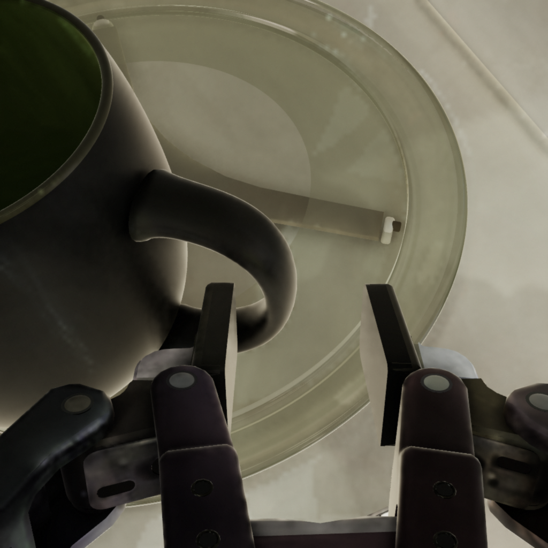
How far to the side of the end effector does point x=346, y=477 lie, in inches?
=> My estimate is 0.7 in to the right.
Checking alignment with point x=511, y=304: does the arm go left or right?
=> From what I can see, right.
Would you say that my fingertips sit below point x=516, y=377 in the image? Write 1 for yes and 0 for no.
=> 0.
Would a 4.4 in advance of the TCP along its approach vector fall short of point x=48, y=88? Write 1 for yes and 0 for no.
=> 0
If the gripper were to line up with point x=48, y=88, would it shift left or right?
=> My answer: left.
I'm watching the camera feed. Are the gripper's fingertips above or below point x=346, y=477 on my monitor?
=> In the shot, the gripper's fingertips are above point x=346, y=477.
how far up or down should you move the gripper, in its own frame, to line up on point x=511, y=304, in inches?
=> It's 1.6 in down in the gripper's frame.
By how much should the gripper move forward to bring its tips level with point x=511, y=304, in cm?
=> About 7.0 cm along the axis.
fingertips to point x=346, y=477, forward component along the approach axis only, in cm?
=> It's 1.3 cm.
